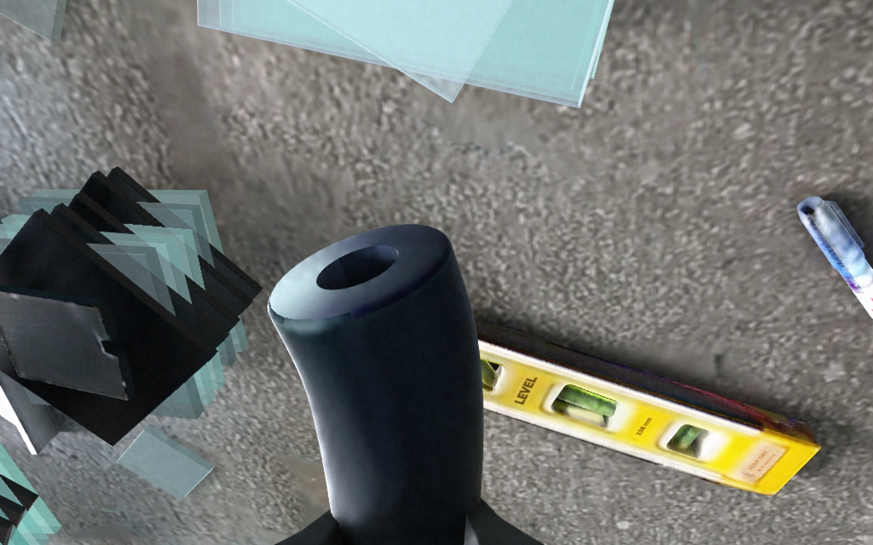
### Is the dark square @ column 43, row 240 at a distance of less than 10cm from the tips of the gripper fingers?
nope

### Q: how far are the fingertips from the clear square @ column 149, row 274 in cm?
~14.7cm

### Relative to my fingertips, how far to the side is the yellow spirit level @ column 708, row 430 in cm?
15.4cm to the right

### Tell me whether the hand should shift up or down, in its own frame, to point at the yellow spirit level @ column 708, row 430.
down

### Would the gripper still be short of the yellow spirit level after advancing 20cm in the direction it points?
nope

